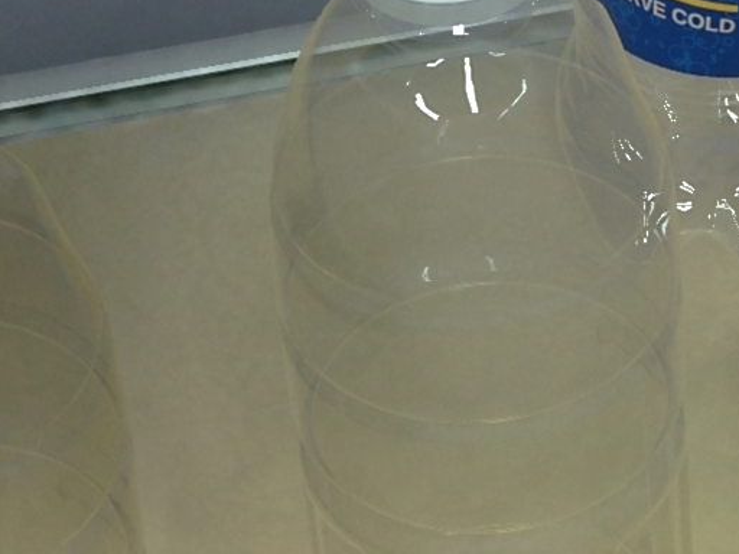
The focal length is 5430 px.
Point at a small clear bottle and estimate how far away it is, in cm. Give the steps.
Pixel: (471, 241)
Edge pixels: (268, 194), (673, 178)
Size in the image = sqrt((673 - 268)^2 + (194 - 178)^2) = 405 px
True size ≈ 6.3 cm
Depth = focal length * true size / size in the image = 5430 * 6.3 / 405 = 84.5 cm
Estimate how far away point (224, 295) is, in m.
1.033
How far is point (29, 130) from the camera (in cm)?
110.6
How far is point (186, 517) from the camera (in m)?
0.992
